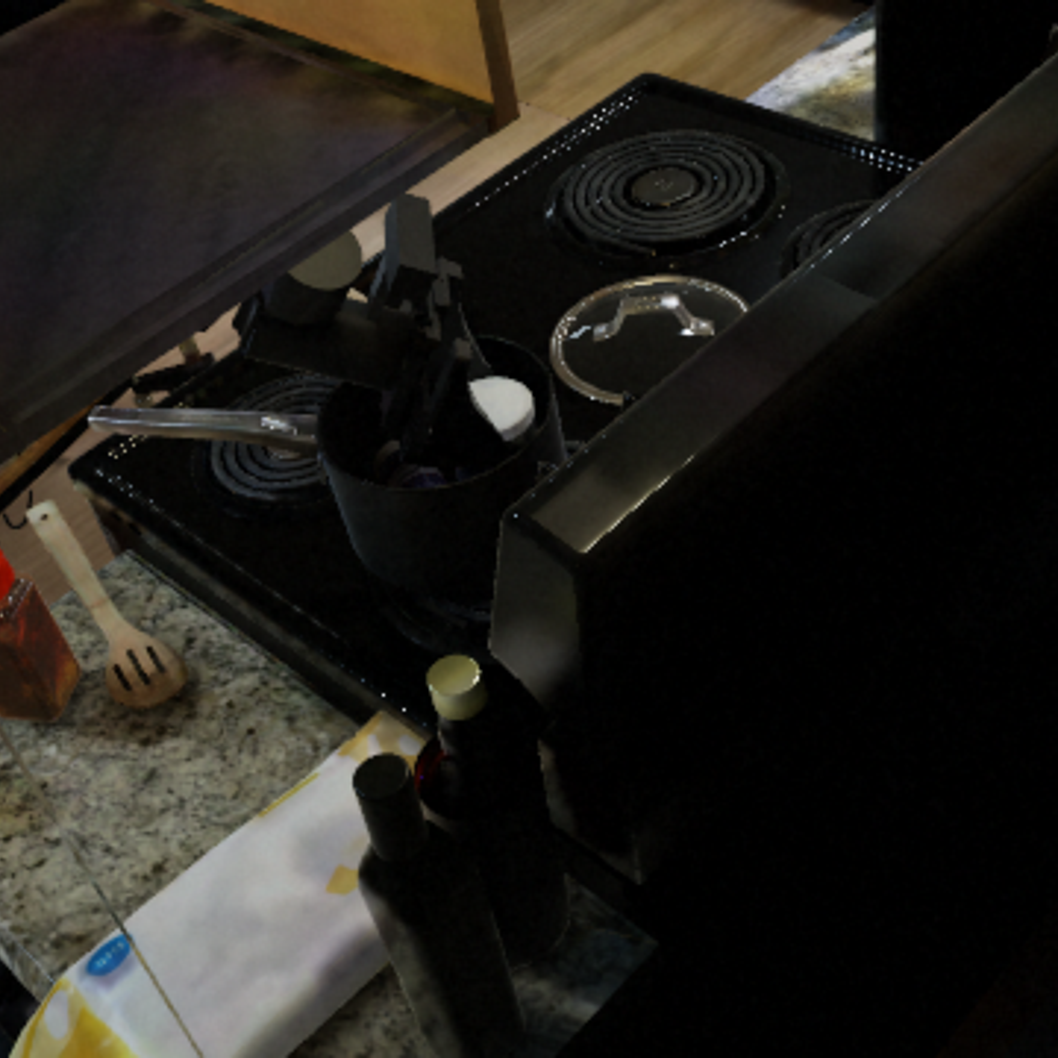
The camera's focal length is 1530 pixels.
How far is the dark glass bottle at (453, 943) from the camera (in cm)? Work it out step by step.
Actual size: about 6.2 cm
Endpoints: (394, 967), (496, 926)
Size in the image = sqrt((496 - 394)^2 + (967 - 926)^2) = 110 px
Depth = focal length * actual size / size in the image = 1530 * 6.2 / 110 = 86.2 cm
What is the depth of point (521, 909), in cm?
92.3
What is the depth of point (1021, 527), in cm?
120.9
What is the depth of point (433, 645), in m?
1.102
